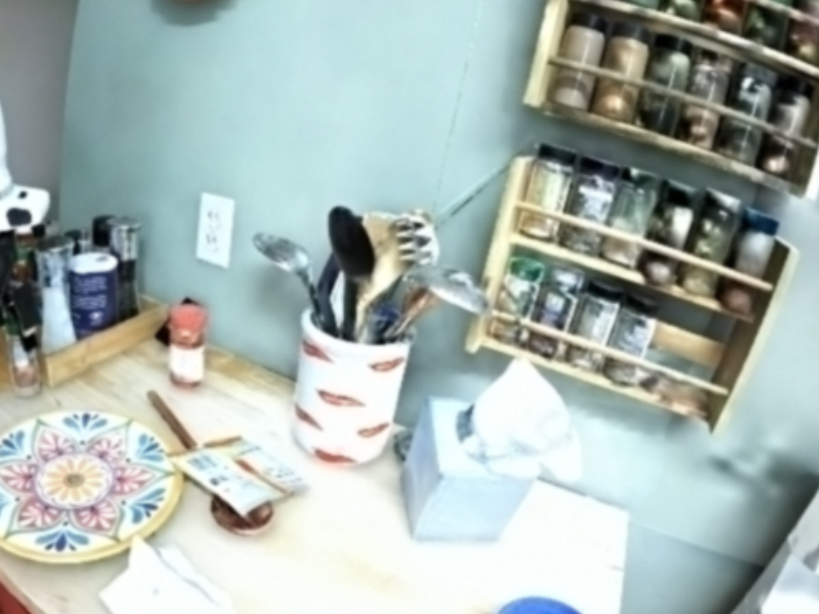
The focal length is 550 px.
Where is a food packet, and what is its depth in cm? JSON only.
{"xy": [250, 477], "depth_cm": 57.7}
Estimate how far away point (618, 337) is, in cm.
60.0
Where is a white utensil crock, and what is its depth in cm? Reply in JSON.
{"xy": [355, 395], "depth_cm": 64.6}
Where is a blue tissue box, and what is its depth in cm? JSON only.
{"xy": [489, 454], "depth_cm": 54.7}
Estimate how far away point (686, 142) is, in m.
0.51
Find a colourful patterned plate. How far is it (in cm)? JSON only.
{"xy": [38, 499], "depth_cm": 48.5}
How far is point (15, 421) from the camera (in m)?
0.59
